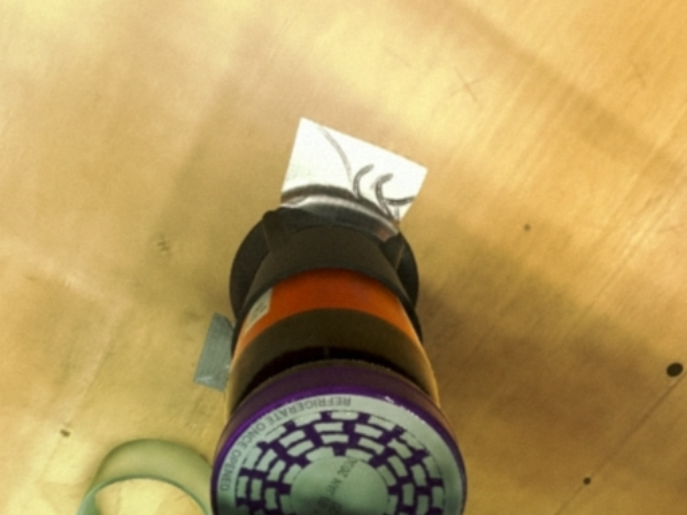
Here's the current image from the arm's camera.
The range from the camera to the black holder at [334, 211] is 22 centimetres.
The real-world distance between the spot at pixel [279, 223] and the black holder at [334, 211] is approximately 3 centimetres.
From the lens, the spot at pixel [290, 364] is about 12 centimetres away.
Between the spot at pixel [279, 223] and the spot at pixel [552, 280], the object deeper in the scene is the spot at pixel [552, 280].
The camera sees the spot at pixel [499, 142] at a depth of 22 centimetres.
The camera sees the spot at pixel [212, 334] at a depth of 24 centimetres.
